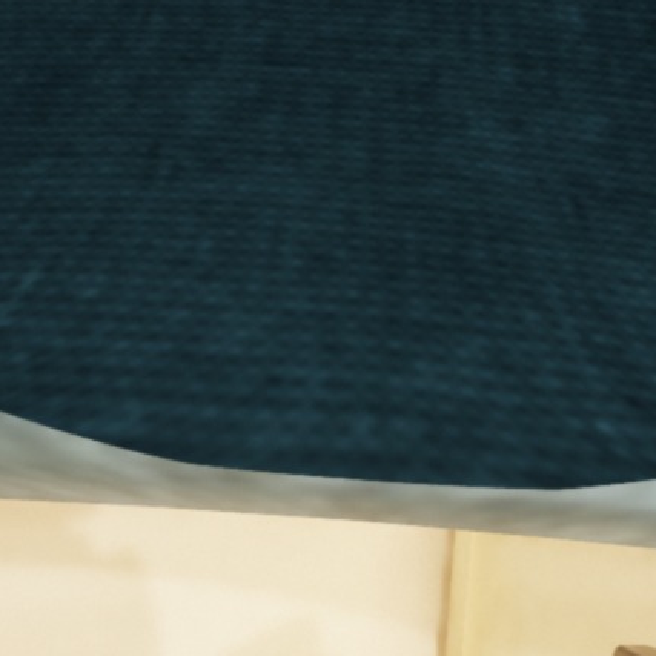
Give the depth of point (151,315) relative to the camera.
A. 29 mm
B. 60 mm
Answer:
B
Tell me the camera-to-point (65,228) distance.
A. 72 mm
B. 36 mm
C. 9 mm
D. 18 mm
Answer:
A
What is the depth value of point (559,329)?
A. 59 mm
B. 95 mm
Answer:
A
